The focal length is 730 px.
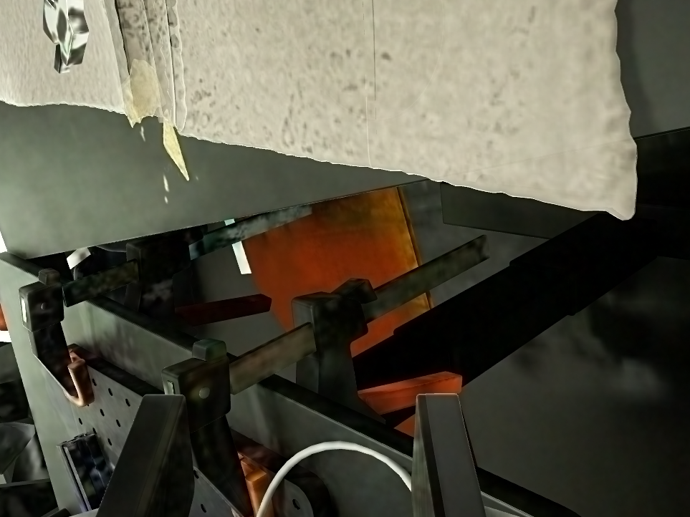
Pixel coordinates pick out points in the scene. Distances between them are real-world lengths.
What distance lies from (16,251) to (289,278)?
3.306 feet

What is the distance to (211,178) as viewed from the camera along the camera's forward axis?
37.8cm

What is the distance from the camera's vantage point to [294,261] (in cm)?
161.5

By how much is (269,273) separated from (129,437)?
5.248 feet

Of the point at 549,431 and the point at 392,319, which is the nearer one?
the point at 549,431

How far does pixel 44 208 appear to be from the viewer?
57.1 centimetres

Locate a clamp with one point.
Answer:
(157,294)

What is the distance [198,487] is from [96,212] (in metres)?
0.197

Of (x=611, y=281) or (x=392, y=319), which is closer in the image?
(x=611, y=281)

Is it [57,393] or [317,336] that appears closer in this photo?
[317,336]

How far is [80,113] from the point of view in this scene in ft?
1.537

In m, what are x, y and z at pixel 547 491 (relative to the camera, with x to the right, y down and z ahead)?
(0.359, 0.414, 1.297)

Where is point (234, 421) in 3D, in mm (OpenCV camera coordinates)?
(-63, 94, 419)

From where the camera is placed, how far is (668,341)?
103.5 cm

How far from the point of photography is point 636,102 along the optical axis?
20.4 cm

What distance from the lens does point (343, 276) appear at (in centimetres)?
150.5

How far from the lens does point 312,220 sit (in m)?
1.523

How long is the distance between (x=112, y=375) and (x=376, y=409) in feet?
0.630
